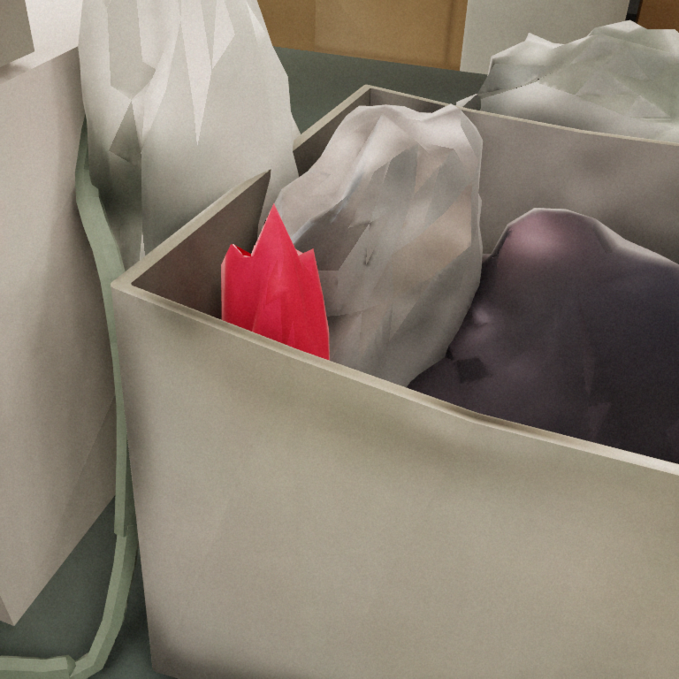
shallower of the surface at (x=443, y=331) and the surface at (x=179, y=426) = The surface at (x=179, y=426)
sensor-to-surface at (x=596, y=10) distance = 156 cm
the surface at (x=87, y=606) vs the surface at (x=352, y=627) nearer camera = The surface at (x=352, y=627)
the surface at (x=154, y=301) depth = 18 cm
estimated depth of the surface at (x=603, y=109) = 31 cm
Euclidean distance the surface at (x=443, y=331) to the surface at (x=352, y=627) = 9 cm
Euclidean distance the surface at (x=596, y=10) to the surface at (x=87, y=606) = 162 cm
